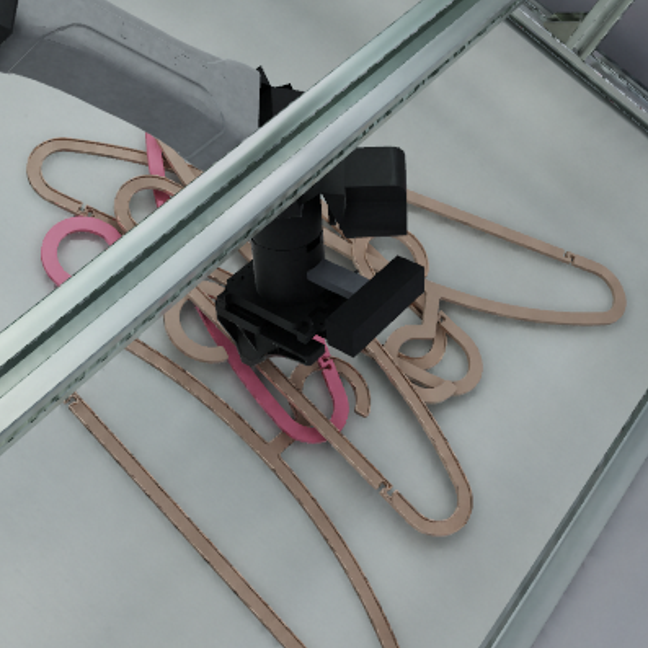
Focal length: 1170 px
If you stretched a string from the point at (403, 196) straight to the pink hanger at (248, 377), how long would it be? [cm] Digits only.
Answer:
26.1
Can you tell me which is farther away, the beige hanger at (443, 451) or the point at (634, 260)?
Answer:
point at (634, 260)
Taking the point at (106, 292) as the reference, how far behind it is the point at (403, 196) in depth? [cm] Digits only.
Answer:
38.3
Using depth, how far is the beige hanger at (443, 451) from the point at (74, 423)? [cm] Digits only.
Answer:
32.6
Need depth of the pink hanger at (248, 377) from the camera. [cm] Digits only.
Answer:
102.8
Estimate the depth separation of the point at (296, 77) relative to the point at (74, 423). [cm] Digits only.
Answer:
25.4
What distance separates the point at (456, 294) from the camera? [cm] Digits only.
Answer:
114.4
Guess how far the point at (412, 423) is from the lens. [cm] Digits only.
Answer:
107.8
